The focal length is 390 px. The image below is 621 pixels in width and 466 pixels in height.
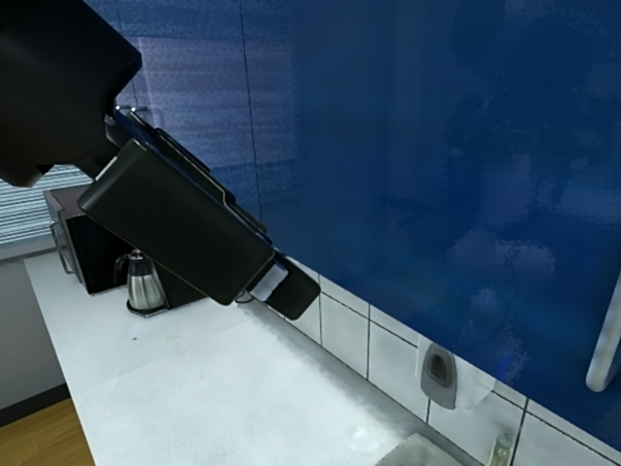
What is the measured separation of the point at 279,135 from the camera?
1.409 ft

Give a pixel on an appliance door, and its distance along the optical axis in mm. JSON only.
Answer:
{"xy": [54, 203], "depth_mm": 1635}

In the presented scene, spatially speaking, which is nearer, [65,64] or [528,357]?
[65,64]

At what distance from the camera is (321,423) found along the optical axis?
926 millimetres

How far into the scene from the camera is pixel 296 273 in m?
0.178

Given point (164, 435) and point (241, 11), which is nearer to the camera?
point (241, 11)

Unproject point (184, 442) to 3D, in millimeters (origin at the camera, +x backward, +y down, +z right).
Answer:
(-902, 491, -288)

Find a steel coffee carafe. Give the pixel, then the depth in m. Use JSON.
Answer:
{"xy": [143, 278], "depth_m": 1.406}

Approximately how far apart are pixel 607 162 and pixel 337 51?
0.219 m

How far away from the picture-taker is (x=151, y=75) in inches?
27.25

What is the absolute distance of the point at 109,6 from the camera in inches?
30.26

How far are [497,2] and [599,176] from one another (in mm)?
109

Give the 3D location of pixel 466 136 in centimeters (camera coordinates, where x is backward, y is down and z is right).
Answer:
(-24.5, -6.1, 10.1)

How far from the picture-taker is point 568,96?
0.192 meters

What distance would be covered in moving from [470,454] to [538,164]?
83.3cm

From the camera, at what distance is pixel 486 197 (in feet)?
0.795

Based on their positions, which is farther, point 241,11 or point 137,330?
point 137,330

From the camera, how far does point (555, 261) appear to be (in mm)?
215

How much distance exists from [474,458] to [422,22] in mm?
888
